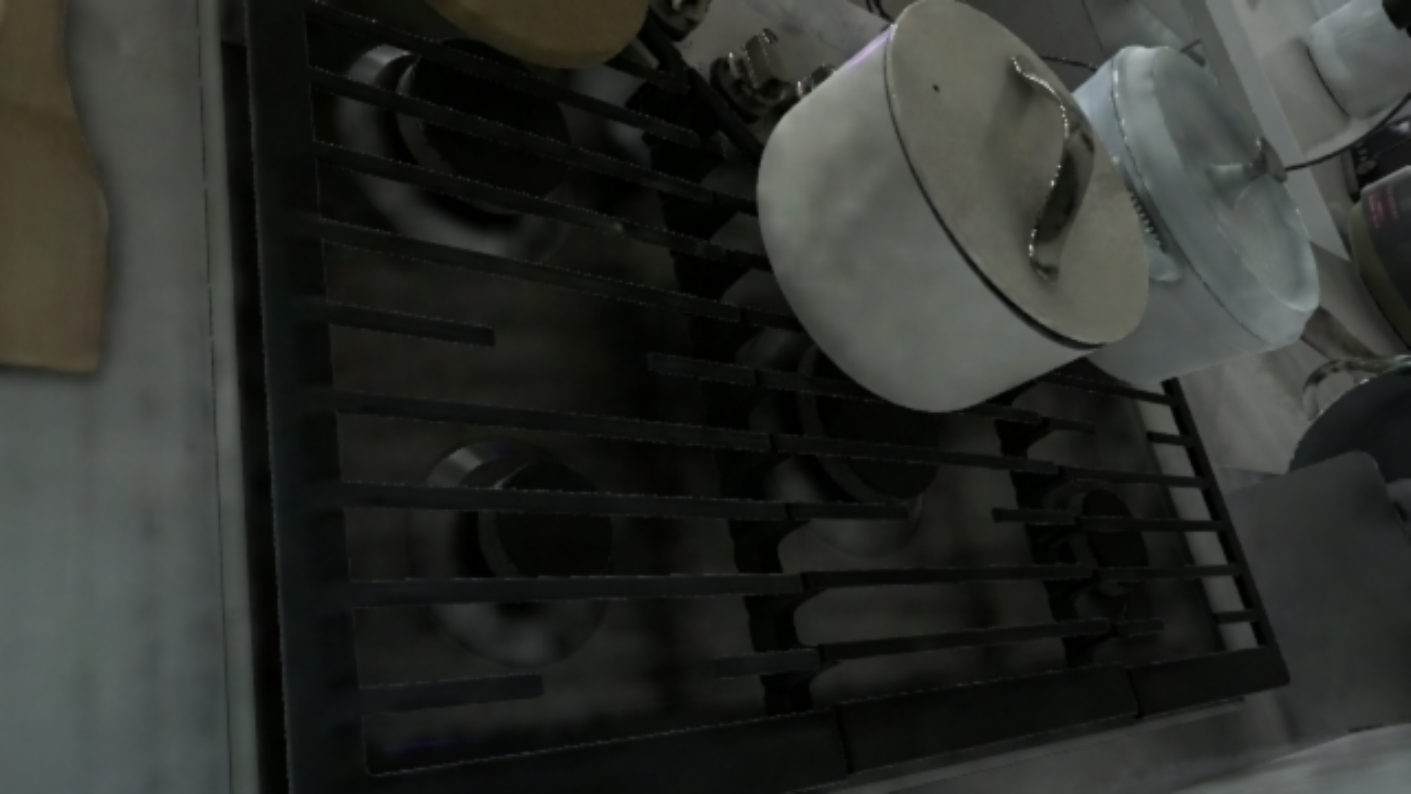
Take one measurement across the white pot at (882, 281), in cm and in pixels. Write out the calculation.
Physical size ~ 18.3 cm
Edge pixels: (800, 100), (992, 396)
Apparent size = sqrt((992 - 800)**2 + (396 - 100)**2) = 353 px
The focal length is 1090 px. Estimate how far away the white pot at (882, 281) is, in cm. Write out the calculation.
Distance from the camera = focal length * physical size / apparent size = 1090 * 18.3 / 353 = 56.5 cm
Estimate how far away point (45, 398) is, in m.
0.36
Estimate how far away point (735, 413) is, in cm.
56.2
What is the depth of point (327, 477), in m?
0.37
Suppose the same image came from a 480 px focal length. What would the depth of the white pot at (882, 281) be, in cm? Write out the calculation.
Distance from the camera = focal length * physical size / apparent size = 480 * 18.3 / 353 = 24.9 cm
